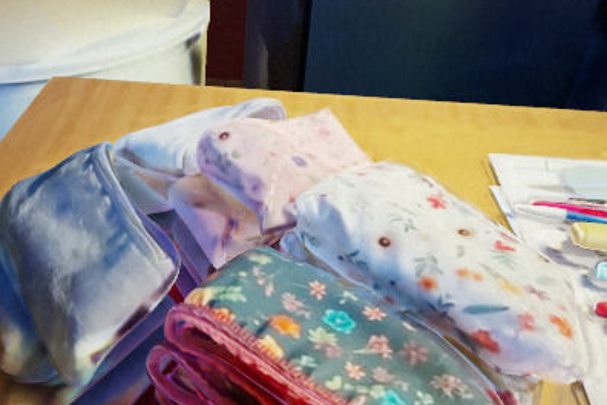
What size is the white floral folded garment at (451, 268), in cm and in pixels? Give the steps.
Physical span ≈ 13.4 cm
Endpoints: (321, 181), (588, 359)
Span in pixels = √((588 - 321)² + (359 - 181)²) = 321 px
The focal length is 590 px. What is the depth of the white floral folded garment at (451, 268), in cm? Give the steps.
Distance from the camera = focal length · physical span / span in pixels = 590 · 13.4 / 321 = 24.6 cm
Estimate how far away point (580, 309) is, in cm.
36.7
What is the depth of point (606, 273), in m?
0.382
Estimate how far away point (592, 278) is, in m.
0.390
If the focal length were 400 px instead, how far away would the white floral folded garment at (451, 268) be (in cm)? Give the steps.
Distance from the camera = focal length · physical span / span in pixels = 400 · 13.4 / 321 = 16.7 cm
